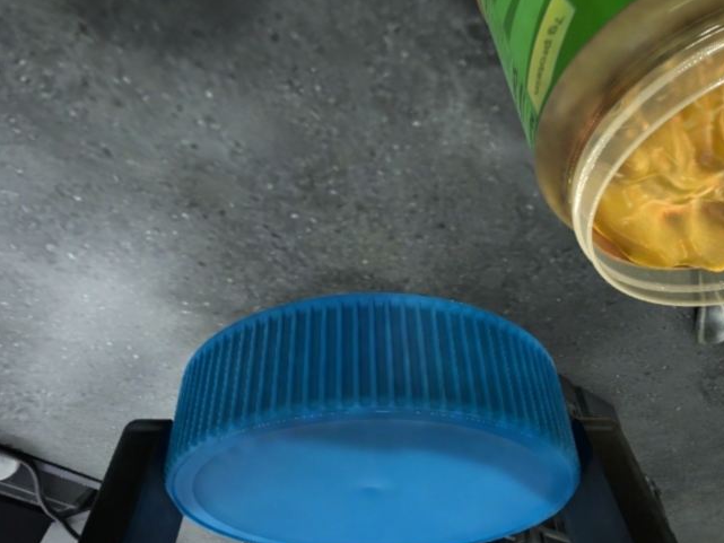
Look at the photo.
Please tell me the depth of the black power cable at 16,454 as seen from the camera.
roughly 44.8 centimetres
What's the spatial distance between the black power cable at 16,454 and point 27,7?
roughly 36.5 centimetres
How far away does point 27,7 sit from the point where this was shot?
roughly 20.2 centimetres
What is the depth value of the blue jar lid at 462,400?
roughly 8.2 centimetres
